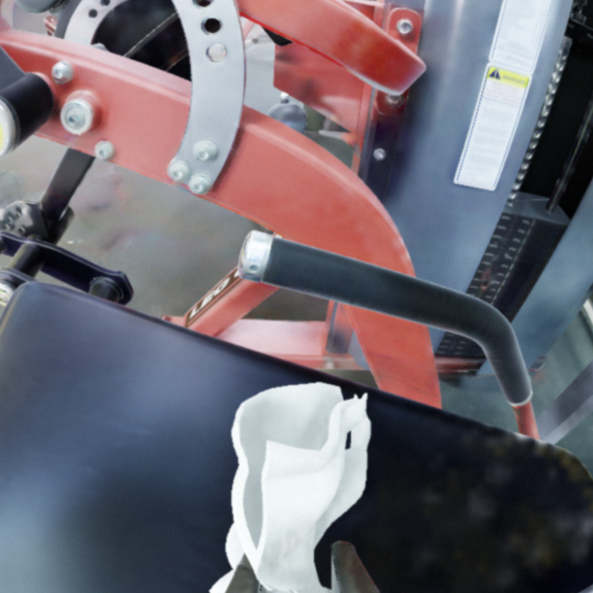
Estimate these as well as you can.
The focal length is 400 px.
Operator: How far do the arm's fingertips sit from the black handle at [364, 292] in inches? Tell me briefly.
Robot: My estimate: 8.7in.
